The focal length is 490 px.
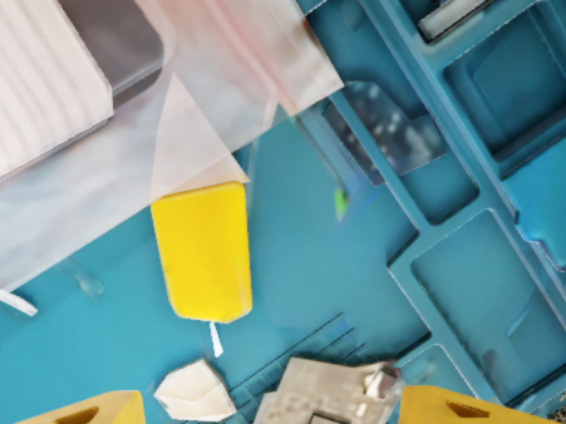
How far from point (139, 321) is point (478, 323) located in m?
0.113

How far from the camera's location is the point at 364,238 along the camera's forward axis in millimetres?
158

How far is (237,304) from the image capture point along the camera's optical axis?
0.505 feet

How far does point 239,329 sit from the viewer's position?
16.0 centimetres

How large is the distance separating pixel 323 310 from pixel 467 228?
0.177ft

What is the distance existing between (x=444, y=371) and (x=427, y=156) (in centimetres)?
7.5

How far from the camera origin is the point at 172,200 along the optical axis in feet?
0.476

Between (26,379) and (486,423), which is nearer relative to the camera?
(486,423)

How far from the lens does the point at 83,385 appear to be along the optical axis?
158 mm

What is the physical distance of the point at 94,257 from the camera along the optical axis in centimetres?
15.0

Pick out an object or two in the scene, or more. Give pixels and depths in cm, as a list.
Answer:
- white scrap (207,397): 15.8 cm

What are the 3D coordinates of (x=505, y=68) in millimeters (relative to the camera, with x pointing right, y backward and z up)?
(68, -151, 44)

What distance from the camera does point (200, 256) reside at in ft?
0.490

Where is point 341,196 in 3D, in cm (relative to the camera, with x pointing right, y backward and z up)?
(1.8, -15.4, 0.5)

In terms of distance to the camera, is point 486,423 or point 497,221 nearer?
point 486,423

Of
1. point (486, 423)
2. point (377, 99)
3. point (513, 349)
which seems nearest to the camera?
point (486, 423)

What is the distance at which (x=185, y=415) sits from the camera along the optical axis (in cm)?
16.1

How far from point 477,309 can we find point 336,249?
53mm
